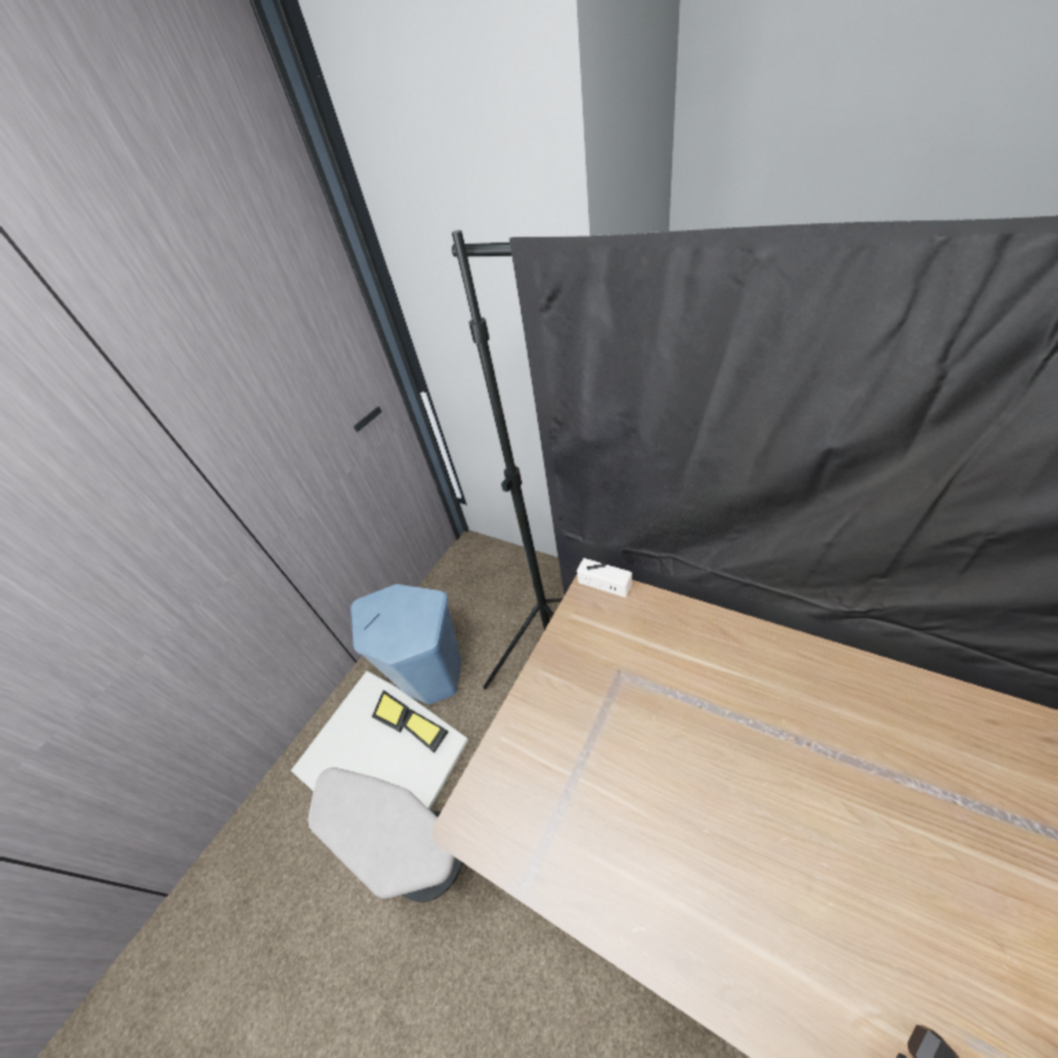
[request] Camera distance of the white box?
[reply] 1.21 m from the camera.
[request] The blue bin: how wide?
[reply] It's about 0.35 m across.
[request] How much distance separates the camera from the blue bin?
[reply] Maybe 1.70 m.
